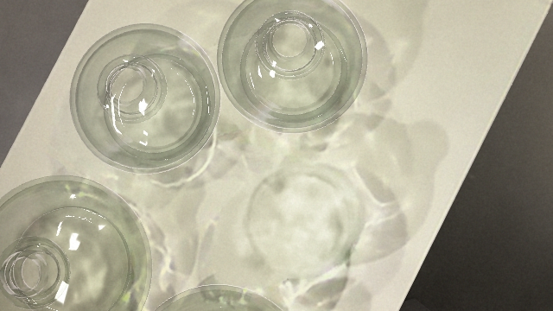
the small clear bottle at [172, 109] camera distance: 65 centimetres
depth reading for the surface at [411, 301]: 160 centimetres
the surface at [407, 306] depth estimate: 155 centimetres
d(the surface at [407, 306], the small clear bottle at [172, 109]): 99 centimetres
